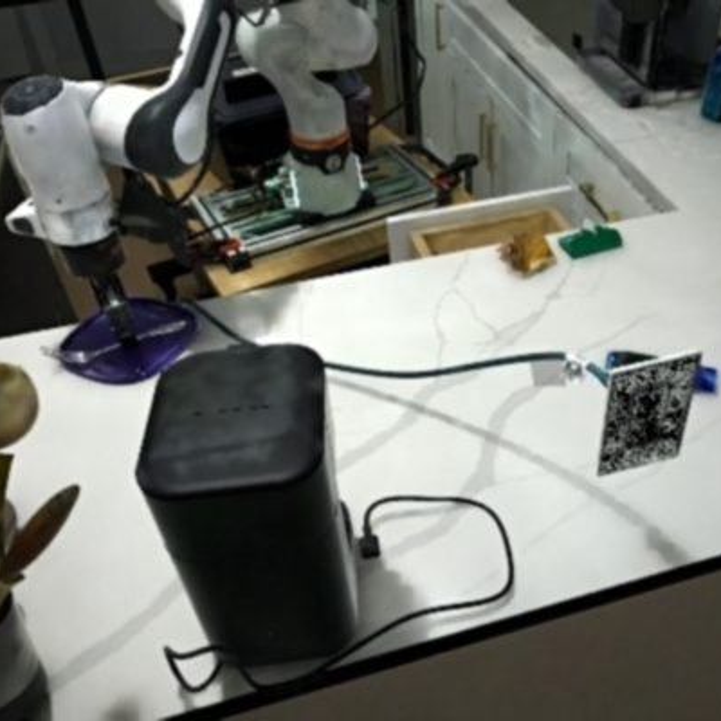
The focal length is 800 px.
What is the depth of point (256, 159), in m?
1.720
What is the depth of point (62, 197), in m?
0.916
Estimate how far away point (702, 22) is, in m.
1.677
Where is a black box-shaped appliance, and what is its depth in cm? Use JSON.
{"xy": [262, 410], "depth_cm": 64.5}
